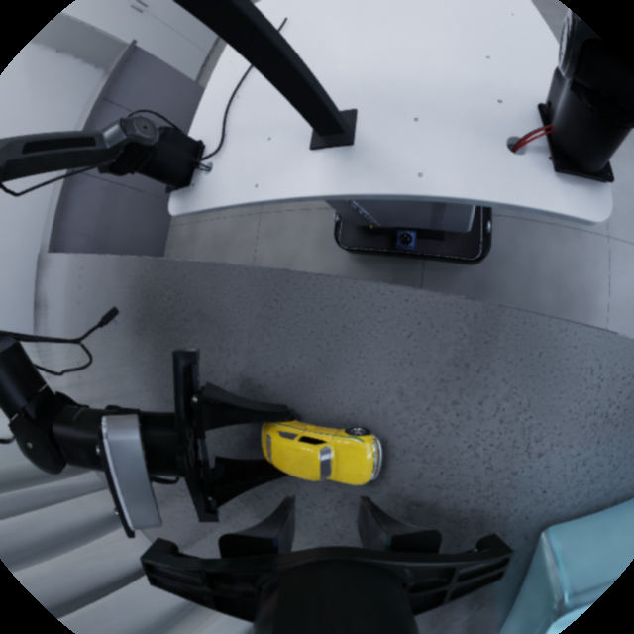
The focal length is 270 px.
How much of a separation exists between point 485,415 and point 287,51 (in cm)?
33.6

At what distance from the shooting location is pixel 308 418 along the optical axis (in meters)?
0.223

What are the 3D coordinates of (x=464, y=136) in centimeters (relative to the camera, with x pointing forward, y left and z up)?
(22.6, -16.2, 19.9)

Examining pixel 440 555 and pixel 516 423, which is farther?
pixel 516 423

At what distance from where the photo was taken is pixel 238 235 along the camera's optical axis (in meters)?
1.370

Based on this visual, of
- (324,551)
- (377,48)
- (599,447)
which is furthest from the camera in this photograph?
(377,48)

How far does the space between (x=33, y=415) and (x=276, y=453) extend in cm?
21.7

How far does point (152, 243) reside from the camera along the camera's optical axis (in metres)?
1.586

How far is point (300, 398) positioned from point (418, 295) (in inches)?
5.01

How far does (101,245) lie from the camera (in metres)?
1.258

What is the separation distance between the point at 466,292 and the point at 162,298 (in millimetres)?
941

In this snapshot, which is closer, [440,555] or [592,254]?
[440,555]

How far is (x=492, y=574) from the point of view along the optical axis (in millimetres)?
65

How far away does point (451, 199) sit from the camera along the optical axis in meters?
0.244

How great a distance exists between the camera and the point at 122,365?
38.6cm

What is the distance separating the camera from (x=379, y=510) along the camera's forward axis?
12.0 cm

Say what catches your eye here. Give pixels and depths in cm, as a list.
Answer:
- yellow toy car [318,446]: 18.1 cm

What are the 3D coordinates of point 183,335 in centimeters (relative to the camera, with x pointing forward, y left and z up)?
(29.7, 15.7, -2.2)
